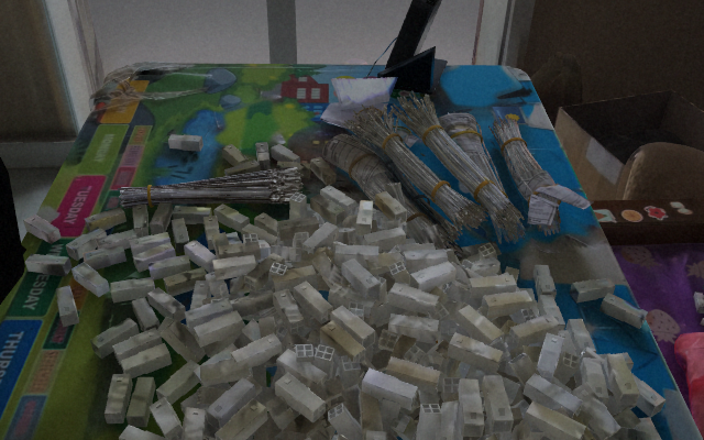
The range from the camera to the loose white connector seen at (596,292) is 0.458 meters.
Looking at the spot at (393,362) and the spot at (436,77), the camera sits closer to the spot at (393,362).
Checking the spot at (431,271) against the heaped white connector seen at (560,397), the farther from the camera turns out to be the spot at (431,271).
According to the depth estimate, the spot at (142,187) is 0.526 meters from the camera.
